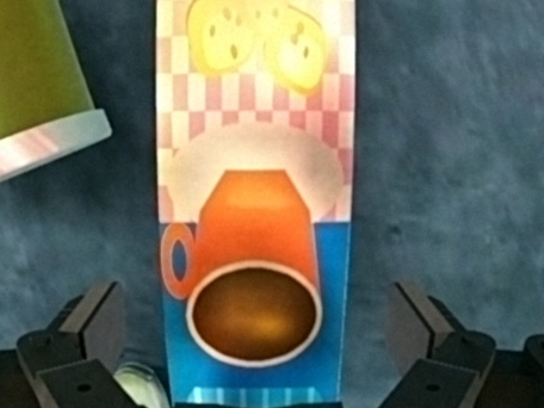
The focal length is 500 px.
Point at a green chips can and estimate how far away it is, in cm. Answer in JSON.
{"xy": [8, 61], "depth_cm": 11.5}
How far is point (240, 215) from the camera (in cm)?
13.3
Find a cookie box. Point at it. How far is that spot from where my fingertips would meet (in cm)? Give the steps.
Where the fingertips would meet: at (255, 307), depth: about 15.1 cm
Cookie box: at (236, 142), depth: about 13.0 cm
Ahead = object depth - fingertip depth = 13.0 - 15.1 = -2.1 cm
Right of the fingertips: about -0.5 cm
Down from the fingertips: about -5.0 cm
Straight-line distance = sqrt(ahead^2 + right^2 + down^2) = sqrt((-2.1)^2 + (-0.5)^2 + (-5.0)^2) = 5.4 cm
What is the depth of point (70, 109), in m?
0.13
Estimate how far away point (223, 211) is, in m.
0.13
